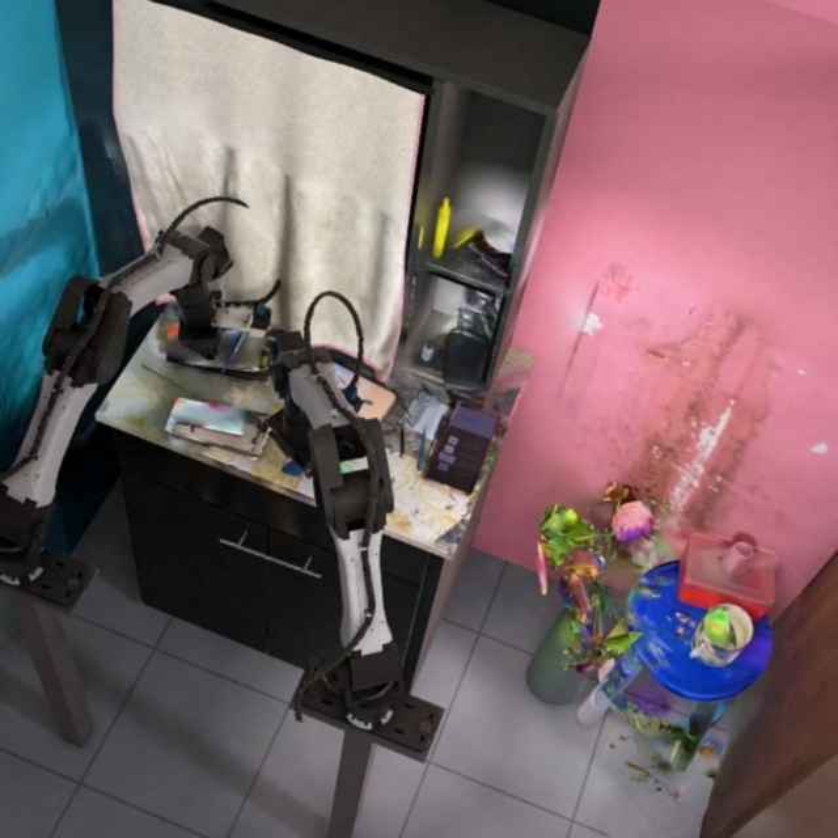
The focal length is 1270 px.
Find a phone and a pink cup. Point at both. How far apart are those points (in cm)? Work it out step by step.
Phone: pixel (462, 434), depth ≈ 209.3 cm
Pink cup: pixel (735, 561), depth ≈ 233.5 cm
Difference in the image plane ≈ 56.3 cm
Depth difference = 233.5 - 209.3 = 24.2 cm
Distance = √(difference in the image plane² + depth difference²) = √(56.3² + 24.2²) = 61.3 cm
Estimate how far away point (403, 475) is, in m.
2.047
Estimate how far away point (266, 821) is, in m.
2.427
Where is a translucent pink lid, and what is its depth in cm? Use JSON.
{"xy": [698, 564], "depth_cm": 236.8}
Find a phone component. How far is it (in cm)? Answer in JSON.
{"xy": [237, 426], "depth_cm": 204.7}
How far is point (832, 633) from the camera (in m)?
2.156
